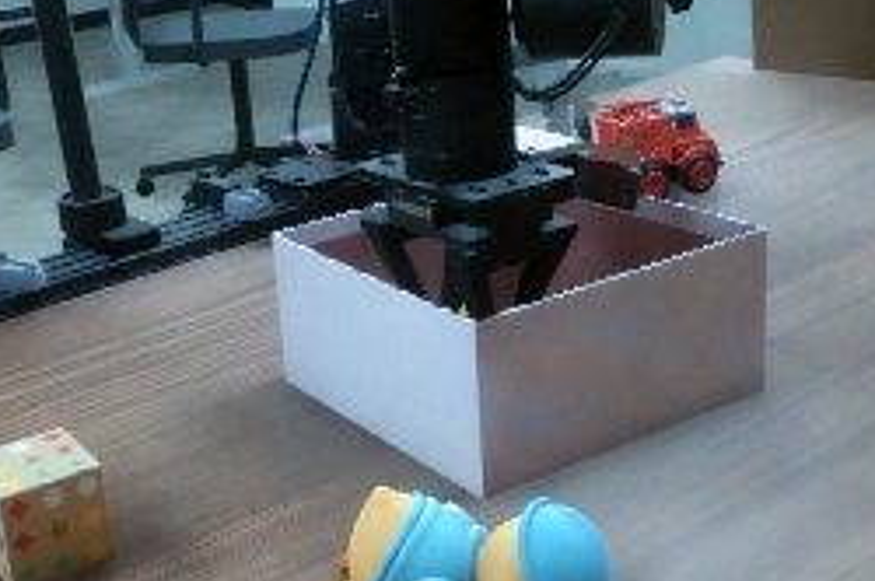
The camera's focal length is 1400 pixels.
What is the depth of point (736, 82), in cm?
143.2
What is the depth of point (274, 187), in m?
1.13
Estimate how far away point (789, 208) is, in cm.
103.3
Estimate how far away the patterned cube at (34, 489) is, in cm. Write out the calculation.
Real size ~ 6.5 cm
Opposite edges: (19, 441), (62, 576)
Apparent size = sqrt((62 - 19)**2 + (576 - 441)**2) = 142 px
Distance = focal length * real size / apparent size = 1400 * 6.5 / 142 = 64.1 cm
